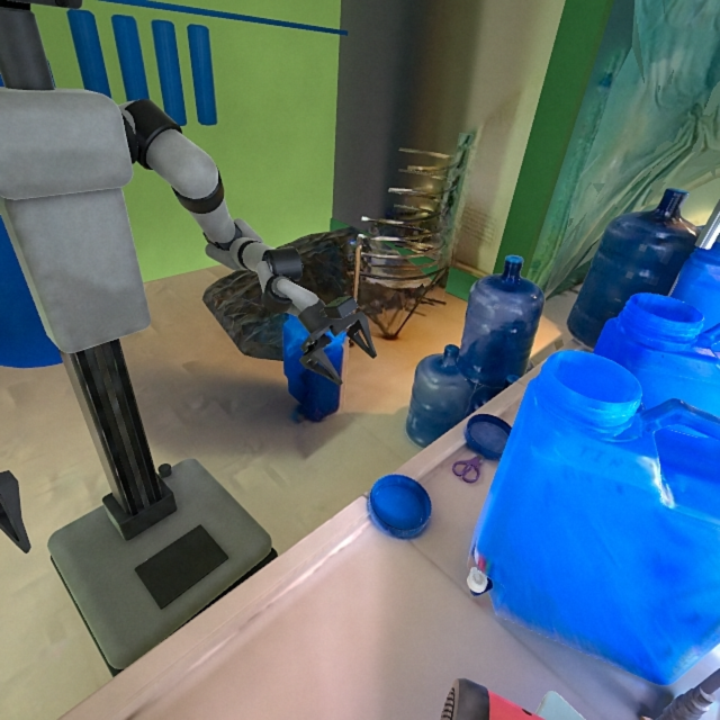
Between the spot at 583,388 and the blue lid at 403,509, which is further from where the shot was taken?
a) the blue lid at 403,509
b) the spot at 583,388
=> a
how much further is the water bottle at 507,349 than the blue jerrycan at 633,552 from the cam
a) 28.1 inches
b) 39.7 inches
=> b
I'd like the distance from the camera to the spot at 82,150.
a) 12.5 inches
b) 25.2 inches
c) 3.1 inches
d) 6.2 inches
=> b
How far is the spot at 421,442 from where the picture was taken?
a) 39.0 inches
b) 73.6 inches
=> b
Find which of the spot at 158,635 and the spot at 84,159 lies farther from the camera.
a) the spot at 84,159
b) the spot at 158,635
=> b
